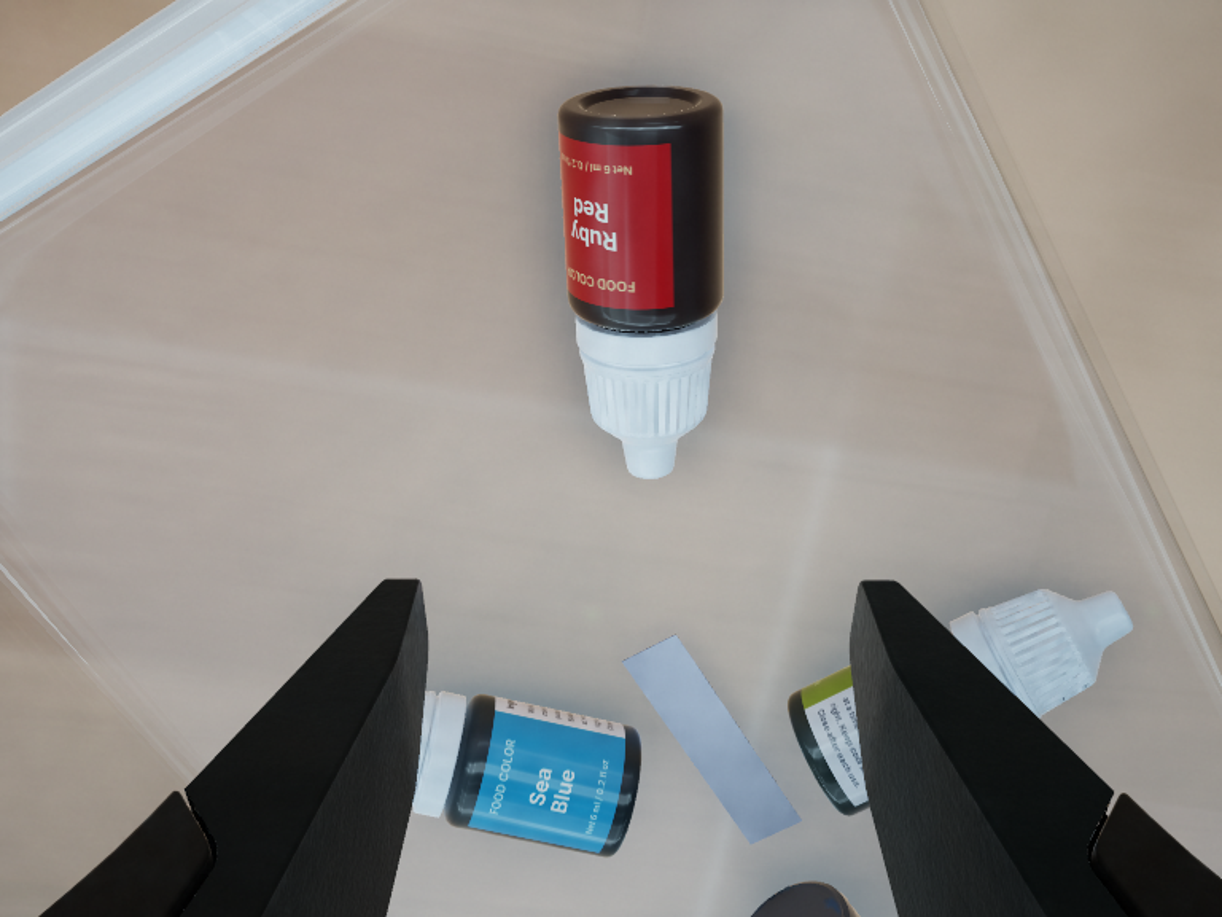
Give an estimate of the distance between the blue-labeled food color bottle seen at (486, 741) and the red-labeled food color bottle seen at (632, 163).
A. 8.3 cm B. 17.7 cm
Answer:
A
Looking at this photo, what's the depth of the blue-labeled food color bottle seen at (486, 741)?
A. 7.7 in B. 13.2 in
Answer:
A
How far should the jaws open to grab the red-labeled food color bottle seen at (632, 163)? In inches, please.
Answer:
0.7 in
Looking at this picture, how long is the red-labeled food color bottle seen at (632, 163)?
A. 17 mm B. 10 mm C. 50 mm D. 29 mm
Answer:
D
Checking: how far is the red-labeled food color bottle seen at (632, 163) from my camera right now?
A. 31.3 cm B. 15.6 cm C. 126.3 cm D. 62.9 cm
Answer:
B
